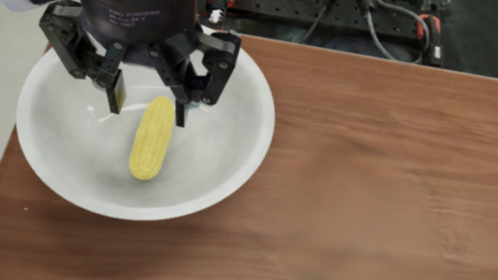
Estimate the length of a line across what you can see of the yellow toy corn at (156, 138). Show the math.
Real size ≈ 3.0 cm
Edges: (137, 133), (169, 142)
Size in pixels = √((169 − 137)² + (142 − 133)²) = 33 px
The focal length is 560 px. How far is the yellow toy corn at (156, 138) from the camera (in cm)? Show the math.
Distance from the camera = focal length × real size ÷ size in pixels = 560 × 3.0 ÷ 33 = 50.9 cm
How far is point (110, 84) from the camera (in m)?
0.44
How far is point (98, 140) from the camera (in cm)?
52.0
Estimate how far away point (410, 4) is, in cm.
74.8
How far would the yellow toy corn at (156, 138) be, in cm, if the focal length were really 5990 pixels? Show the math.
Distance from the camera = focal length × real size ÷ size in pixels = 5990 × 3.0 ÷ 33 = 544.5 cm
